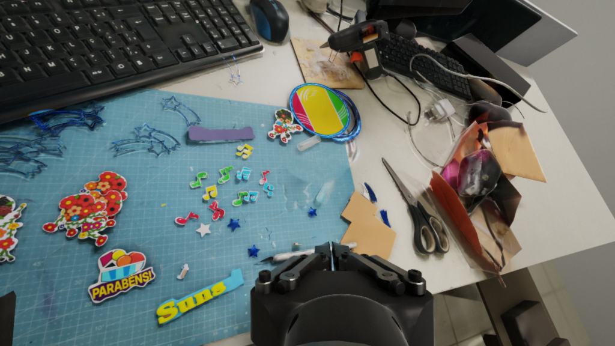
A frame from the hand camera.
[request] Report the point-to-point distance between the flower cutout near column 73, row 207 and the colourful ice cream bowl cutout near column 132, row 273. Measure in inches. Round it. Number only.
[reply] 3
[request] I'm wondering how far the spot at pixel column 211, row 54 is from the black hot glue gun near column 366, row 32. Measure in inches. Round it. Number only.
[reply] 11
[request] Could you figure out which of the black hot glue gun near column 366, row 32 and the flower cutout near column 73, row 207 is farther away?
[reply] black hot glue gun
[request] Range to the spot at pixel column 563, row 345, in inches? Round it. Number only.
[reply] 33
